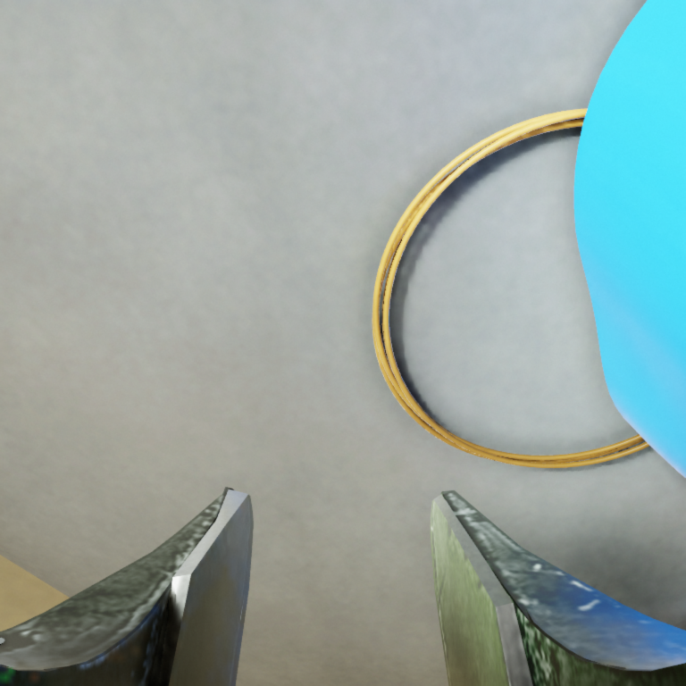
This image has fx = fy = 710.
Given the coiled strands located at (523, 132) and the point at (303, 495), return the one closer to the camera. The coiled strands located at (523, 132)
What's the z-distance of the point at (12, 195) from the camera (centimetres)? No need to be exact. 21 centimetres
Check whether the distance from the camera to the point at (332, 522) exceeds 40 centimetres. No
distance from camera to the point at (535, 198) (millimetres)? 207 millimetres
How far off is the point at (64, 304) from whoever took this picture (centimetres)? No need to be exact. 22 centimetres
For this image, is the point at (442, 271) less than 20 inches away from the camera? Yes
